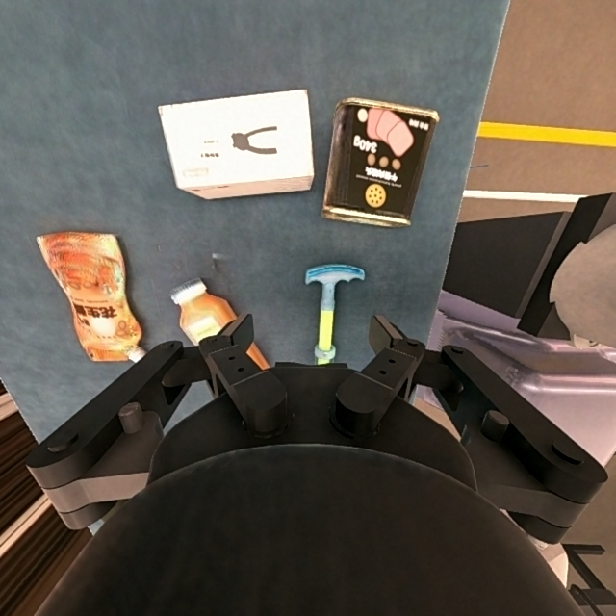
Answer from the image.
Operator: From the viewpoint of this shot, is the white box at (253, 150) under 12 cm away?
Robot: no
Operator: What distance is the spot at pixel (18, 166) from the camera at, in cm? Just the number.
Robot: 23.3
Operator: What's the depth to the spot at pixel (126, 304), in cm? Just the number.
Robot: 27.6
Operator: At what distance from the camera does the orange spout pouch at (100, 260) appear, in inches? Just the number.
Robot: 9.9
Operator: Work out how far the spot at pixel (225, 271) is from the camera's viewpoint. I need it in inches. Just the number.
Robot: 10.6
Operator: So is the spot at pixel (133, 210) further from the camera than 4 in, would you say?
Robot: yes
